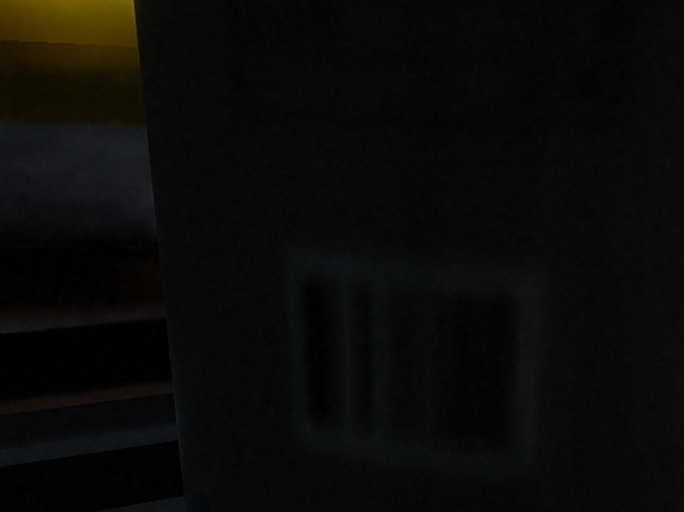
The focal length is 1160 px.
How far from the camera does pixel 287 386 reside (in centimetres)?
12.6

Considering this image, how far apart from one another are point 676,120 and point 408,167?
0.025 m

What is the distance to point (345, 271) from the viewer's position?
118 mm

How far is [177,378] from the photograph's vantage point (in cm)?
14.7

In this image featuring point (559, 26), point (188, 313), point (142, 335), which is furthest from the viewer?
point (142, 335)

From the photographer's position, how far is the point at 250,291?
4.97 inches

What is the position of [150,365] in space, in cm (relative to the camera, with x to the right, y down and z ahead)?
(-4.0, 2.3, 24.1)

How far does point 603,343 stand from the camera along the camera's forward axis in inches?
4.49

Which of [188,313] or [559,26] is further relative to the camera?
[188,313]

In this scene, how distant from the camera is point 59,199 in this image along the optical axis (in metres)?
0.237

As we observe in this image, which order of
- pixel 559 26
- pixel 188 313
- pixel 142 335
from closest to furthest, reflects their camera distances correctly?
pixel 559 26, pixel 188 313, pixel 142 335

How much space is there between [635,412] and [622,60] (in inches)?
1.34

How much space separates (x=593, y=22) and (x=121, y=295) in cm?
15.4

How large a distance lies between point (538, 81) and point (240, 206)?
0.035m

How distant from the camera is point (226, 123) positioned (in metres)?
0.124

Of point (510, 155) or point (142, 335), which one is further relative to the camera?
point (142, 335)

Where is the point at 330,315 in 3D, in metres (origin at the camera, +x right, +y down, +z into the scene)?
(-0.001, 0.006, 0.120)

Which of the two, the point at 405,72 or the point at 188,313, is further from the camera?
the point at 188,313

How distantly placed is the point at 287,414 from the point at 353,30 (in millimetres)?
42

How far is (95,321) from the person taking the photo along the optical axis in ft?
0.733

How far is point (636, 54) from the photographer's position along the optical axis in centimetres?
10.7

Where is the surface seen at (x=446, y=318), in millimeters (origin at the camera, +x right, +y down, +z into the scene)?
(10, 6, 115)
